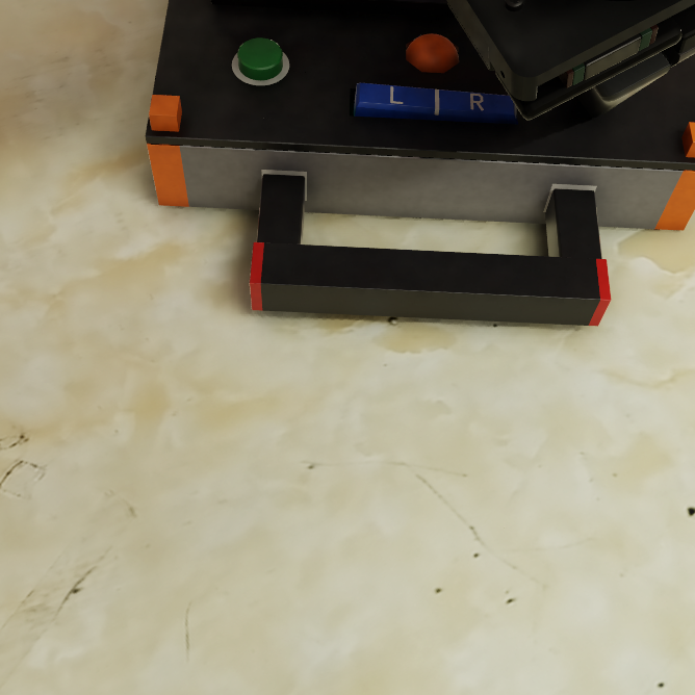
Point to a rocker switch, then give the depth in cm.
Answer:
(396, 103), 36.6 cm

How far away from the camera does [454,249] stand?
38.9 centimetres

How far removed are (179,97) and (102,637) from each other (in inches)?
7.43

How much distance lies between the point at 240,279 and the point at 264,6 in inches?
4.38

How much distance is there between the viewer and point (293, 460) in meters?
0.34

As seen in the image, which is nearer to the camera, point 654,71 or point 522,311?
point 654,71

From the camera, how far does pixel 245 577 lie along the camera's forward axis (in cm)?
31.9

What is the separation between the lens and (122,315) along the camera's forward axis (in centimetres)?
36.8

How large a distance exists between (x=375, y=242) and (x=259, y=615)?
153mm

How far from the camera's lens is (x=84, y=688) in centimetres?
29.9

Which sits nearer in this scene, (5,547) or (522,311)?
(5,547)

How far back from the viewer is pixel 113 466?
0.34 m

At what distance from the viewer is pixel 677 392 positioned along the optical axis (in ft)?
1.18

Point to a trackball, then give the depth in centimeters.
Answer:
(432, 58), 38.1 centimeters

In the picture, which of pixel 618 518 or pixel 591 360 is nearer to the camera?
pixel 618 518

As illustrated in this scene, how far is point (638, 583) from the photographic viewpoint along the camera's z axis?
1.057 ft

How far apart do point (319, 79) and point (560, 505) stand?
18.1 centimetres

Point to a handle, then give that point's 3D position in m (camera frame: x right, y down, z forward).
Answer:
(507, 286), at (0.057, -0.022, 0.350)

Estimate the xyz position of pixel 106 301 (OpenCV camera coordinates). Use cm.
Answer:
(-9.0, -1.7, 37.1)

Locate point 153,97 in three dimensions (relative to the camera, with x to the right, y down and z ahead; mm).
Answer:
(-70, -90, 359)
